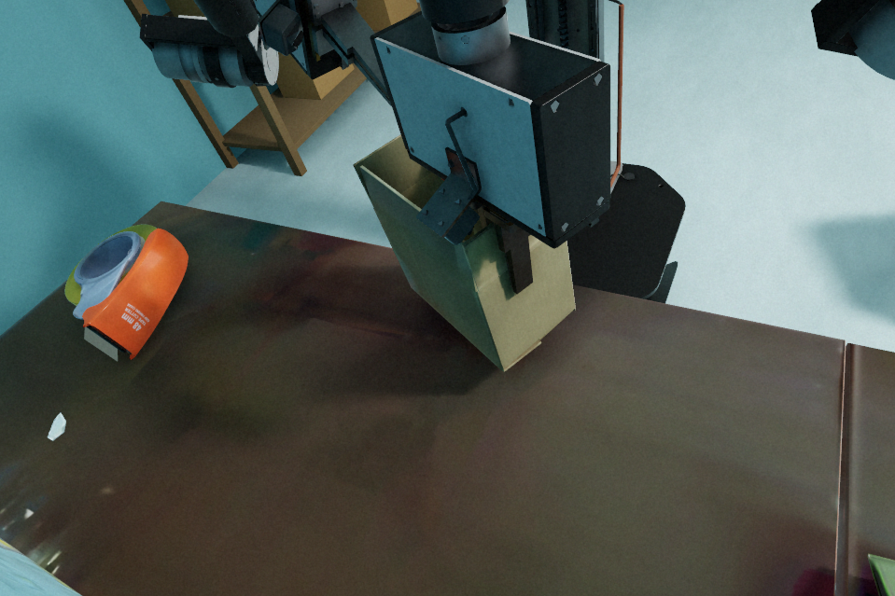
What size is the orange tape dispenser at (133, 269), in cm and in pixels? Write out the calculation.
Physical size: about 14.8 cm
Endpoints: (86, 340), (161, 228)
Apparent size = sqrt((161 - 86)^2 + (340 - 228)^2) = 135 px
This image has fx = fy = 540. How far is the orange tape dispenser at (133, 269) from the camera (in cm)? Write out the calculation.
Depth = focal length * physical size / apparent size = 540 * 14.8 / 135 = 59.2 cm
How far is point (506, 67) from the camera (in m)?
0.253
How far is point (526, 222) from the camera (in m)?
0.291
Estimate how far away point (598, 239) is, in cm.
121.6
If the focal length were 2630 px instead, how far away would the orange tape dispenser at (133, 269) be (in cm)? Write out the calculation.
Depth = focal length * physical size / apparent size = 2630 * 14.8 / 135 = 288.3 cm
